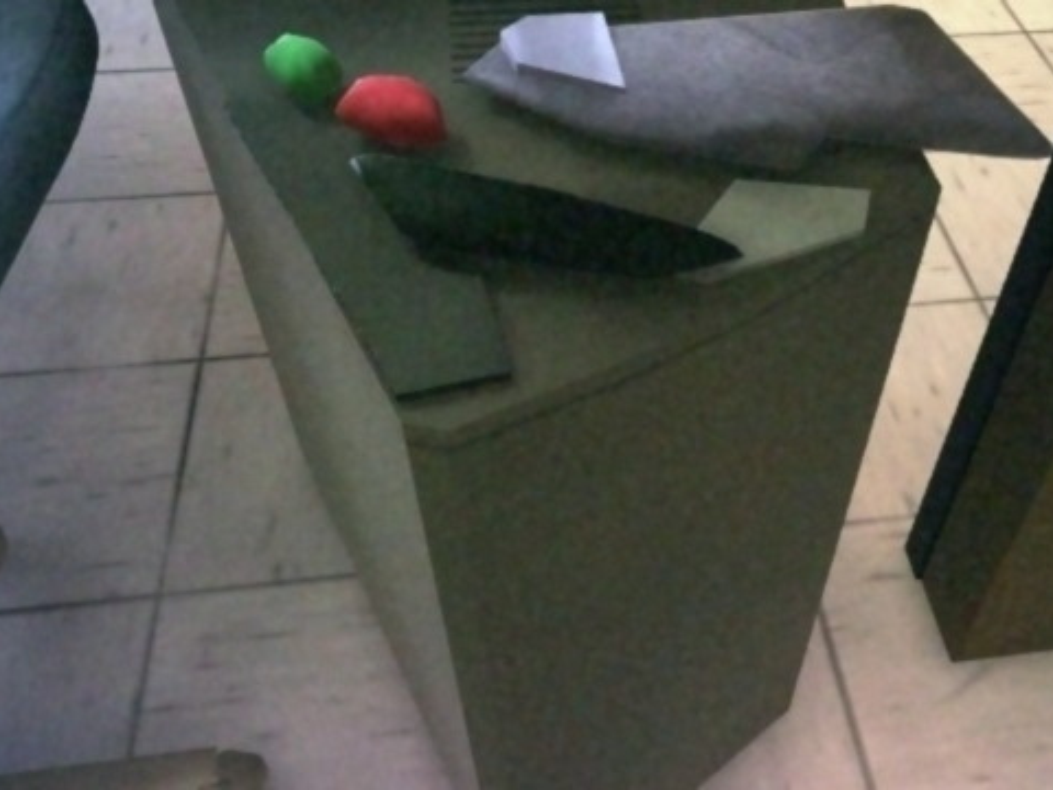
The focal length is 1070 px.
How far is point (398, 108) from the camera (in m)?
0.50
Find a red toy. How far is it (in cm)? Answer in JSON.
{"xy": [404, 106], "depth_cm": 50.2}
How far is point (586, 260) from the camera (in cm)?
44.6
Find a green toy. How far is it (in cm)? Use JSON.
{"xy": [295, 69], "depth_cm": 52.3}
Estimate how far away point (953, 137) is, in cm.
52.2
